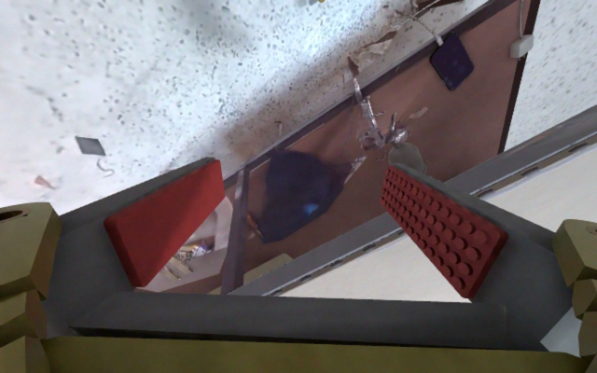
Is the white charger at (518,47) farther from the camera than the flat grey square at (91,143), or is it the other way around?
the flat grey square
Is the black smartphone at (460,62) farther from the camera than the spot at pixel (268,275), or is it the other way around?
the black smartphone at (460,62)
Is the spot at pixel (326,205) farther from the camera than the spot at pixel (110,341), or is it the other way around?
the spot at pixel (326,205)
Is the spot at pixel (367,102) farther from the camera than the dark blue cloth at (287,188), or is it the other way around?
the dark blue cloth at (287,188)
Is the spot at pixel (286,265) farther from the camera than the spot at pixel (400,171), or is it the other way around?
the spot at pixel (286,265)
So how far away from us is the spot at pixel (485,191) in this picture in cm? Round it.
about 19 centimeters
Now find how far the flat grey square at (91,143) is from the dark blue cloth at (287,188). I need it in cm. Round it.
about 103 centimeters
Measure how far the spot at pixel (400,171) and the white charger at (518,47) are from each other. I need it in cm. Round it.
about 78 centimeters
